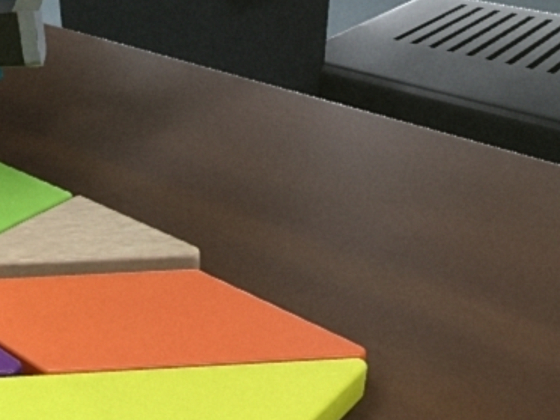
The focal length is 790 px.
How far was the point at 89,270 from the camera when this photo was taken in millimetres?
193

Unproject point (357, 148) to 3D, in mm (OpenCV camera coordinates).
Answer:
(26, -21, 276)

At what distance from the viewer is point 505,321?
0.634 ft

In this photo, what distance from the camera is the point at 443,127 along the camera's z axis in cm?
58.4

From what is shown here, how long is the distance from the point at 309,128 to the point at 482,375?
13.5 cm

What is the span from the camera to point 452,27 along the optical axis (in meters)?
0.72

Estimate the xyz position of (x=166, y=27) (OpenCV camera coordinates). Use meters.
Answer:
(-0.074, -0.118, 0.516)

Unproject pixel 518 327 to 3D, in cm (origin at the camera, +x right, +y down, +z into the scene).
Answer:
(5.5, 2.8, 19.2)

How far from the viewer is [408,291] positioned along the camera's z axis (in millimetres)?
202

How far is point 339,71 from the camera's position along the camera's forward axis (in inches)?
24.38

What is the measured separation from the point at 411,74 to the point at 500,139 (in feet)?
0.29

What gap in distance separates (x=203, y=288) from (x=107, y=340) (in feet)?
0.09

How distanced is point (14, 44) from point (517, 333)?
16.0cm

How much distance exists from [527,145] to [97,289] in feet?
1.42

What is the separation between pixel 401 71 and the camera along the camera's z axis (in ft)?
2.02

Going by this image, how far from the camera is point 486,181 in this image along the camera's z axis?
0.26 m

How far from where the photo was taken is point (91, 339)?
0.540 feet
